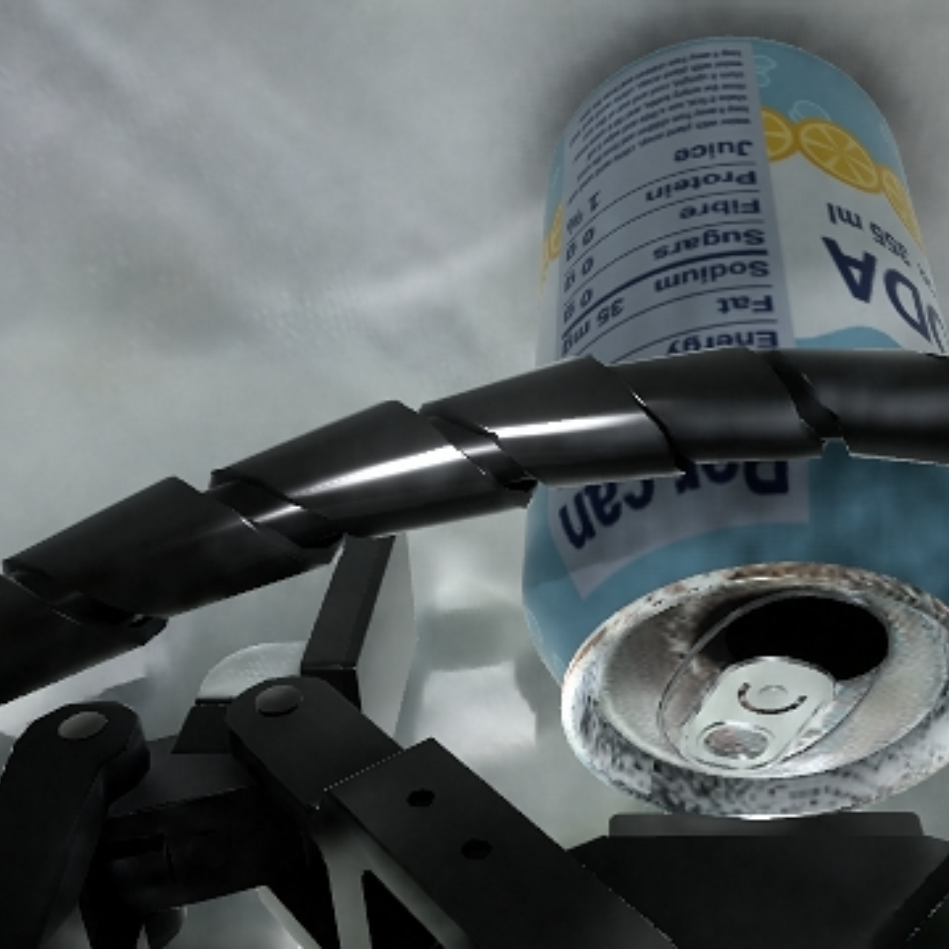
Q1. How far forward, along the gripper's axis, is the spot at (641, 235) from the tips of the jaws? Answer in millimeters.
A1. ~14 mm

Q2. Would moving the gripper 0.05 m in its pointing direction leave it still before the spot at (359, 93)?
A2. Yes

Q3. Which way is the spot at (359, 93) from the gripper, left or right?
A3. Left

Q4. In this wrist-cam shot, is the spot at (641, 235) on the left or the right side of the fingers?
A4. Left

